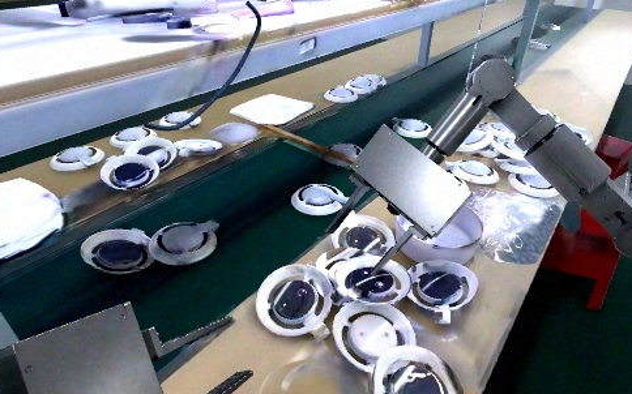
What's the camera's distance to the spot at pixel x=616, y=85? Around 180.7 centimeters.
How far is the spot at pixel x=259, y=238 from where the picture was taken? Around 91.0 centimeters.
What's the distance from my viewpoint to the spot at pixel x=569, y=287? Around 178.7 centimeters.
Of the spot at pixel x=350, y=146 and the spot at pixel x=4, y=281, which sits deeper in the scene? The spot at pixel x=350, y=146.
